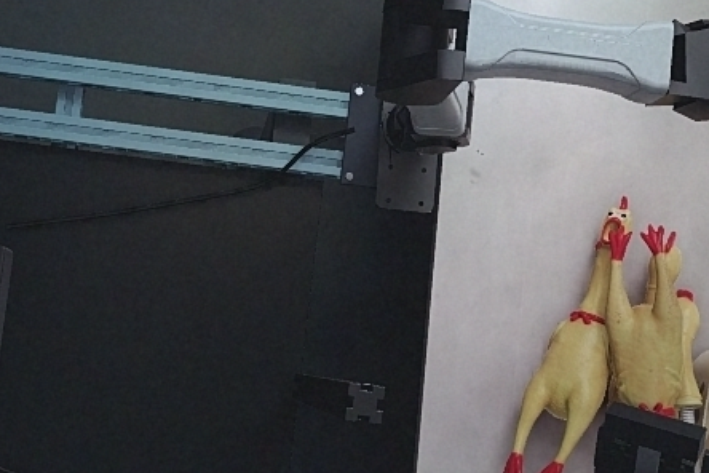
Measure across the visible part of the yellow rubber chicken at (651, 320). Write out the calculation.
True size ≈ 8.5 cm
Edge pixels: (605, 322), (683, 319)
Apparent size = sqrt((683 - 605)^2 + (322 - 319)^2) = 78 px
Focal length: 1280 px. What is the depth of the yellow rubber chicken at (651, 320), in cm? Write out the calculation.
Depth = focal length * true size / apparent size = 1280 * 8.5 / 78 = 139.5 cm
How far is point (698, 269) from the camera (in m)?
1.57
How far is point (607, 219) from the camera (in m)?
1.53
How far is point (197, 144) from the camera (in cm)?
153.9
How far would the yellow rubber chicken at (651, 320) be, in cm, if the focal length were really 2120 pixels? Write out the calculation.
Depth = focal length * true size / apparent size = 2120 * 8.5 / 78 = 231.0 cm
